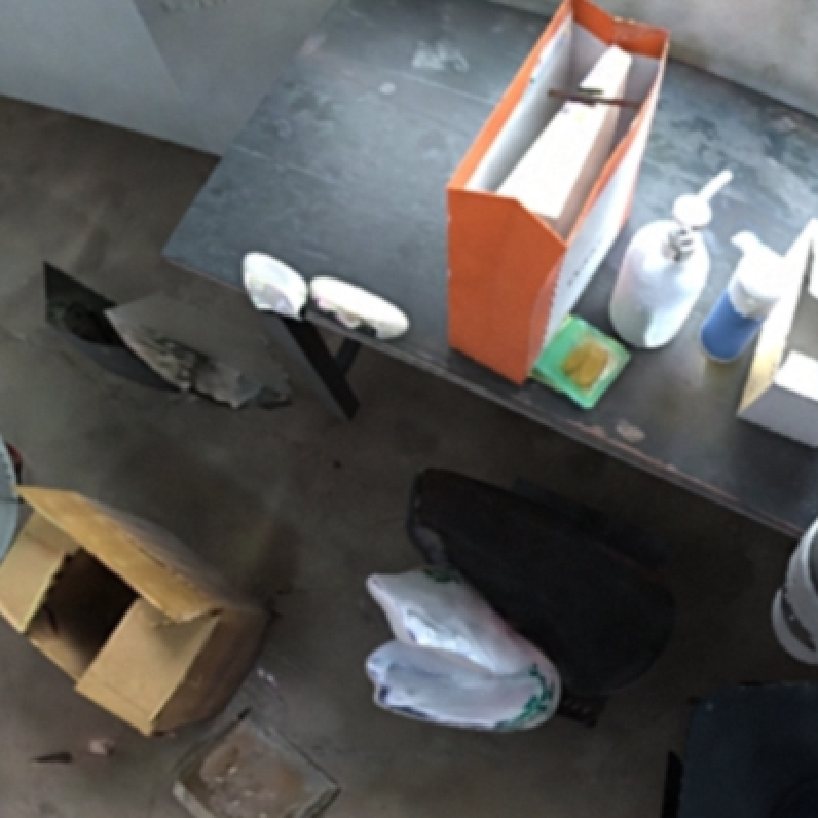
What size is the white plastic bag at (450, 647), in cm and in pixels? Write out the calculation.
True size ≈ 23.9 cm
Opposite edges: (378, 647), (536, 647)
Size in pixels = 536 − 378 = 158 px
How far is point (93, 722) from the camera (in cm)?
143.5
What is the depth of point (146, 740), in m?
1.412
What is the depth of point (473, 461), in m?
1.541
